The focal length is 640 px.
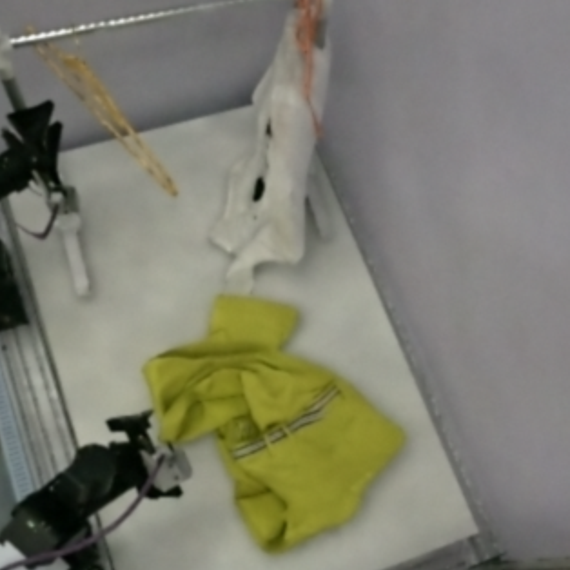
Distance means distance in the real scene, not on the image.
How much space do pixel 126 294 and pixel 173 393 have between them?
260mm

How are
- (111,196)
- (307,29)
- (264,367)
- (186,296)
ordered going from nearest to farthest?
(307,29) → (264,367) → (186,296) → (111,196)

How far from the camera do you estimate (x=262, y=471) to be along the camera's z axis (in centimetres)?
117.3

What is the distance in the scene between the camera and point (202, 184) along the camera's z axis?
1.533 meters

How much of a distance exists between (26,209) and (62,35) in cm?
52.0

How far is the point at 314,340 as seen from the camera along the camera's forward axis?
54.30 inches

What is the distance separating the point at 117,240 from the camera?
146.0cm

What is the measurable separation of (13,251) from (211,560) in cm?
78.3

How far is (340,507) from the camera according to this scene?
3.807ft

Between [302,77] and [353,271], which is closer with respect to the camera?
[302,77]

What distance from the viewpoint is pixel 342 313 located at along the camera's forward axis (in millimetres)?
1410

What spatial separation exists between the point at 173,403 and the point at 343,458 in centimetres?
35.3

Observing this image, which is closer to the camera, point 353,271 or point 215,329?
point 215,329

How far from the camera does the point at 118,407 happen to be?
129.5cm

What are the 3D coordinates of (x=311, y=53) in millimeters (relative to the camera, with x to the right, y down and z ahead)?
(49, -380, 1184)

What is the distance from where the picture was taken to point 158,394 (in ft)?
4.098

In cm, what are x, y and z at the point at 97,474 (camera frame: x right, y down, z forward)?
(-24.4, 24.9, 81.3)

